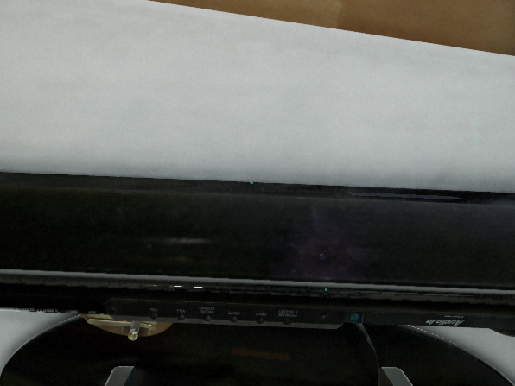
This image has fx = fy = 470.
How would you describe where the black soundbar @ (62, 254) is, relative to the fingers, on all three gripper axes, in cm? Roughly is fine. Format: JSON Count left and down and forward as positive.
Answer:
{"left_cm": 9, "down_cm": -3, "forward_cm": 5}
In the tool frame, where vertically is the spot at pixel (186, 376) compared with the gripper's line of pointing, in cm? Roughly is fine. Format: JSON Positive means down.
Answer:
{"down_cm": 8}
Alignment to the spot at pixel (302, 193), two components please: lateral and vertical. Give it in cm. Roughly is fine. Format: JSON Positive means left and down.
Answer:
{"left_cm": -3, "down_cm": -6}
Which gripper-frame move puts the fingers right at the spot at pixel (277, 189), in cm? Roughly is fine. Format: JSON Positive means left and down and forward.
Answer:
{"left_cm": -1, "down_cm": -6, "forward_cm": 8}
